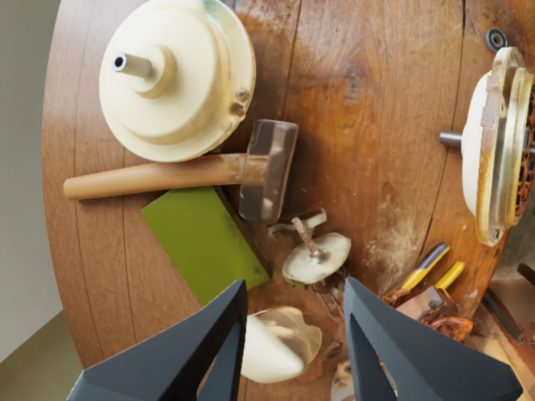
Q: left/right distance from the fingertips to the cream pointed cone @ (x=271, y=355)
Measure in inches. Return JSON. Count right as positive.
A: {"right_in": -0.9}
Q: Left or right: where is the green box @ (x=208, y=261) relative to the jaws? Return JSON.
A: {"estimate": "left"}
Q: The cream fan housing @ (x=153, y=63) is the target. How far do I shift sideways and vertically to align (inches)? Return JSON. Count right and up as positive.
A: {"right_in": -4.8, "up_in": 4.0}
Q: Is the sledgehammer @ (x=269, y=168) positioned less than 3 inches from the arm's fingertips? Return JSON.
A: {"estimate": false}
